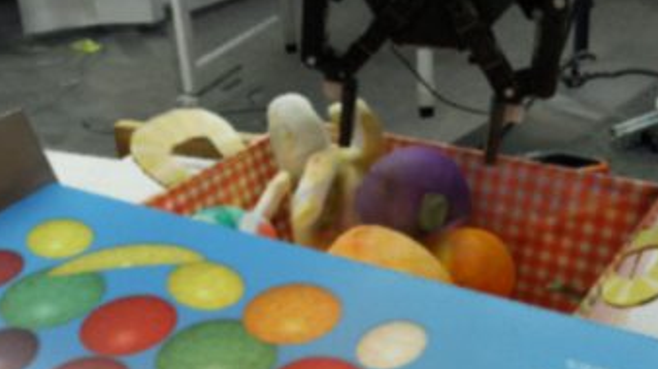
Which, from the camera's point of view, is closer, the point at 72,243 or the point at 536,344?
the point at 536,344

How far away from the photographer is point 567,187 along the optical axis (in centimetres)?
50.2

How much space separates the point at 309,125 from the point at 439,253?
0.398 ft

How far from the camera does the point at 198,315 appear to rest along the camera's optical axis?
0.846ft

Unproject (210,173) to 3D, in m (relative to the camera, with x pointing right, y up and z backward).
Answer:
(-0.073, 0.007, -0.541)

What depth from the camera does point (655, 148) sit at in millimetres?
1014

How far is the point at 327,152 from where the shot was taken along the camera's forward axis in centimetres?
53.0

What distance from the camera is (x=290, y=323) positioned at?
25.1 cm

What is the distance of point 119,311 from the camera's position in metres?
0.263

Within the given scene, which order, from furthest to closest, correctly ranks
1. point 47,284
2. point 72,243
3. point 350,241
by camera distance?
point 350,241, point 72,243, point 47,284

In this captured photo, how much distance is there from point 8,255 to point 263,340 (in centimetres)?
10.7

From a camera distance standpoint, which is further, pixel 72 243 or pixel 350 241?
pixel 350 241

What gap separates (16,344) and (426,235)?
283mm

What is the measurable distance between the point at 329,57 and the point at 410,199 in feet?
0.301

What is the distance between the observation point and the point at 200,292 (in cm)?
26.9

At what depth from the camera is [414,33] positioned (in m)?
0.461

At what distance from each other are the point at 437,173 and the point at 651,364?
0.280m

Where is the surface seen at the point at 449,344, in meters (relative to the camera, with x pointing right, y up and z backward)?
(0.032, -0.043, -0.237)

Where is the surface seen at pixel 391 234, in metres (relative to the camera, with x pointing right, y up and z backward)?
(0.032, -0.026, -0.454)

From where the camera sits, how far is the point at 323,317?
0.252 metres

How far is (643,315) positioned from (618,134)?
1.750ft

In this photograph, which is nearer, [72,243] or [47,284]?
[47,284]

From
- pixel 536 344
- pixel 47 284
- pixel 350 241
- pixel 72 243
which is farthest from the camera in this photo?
pixel 350 241
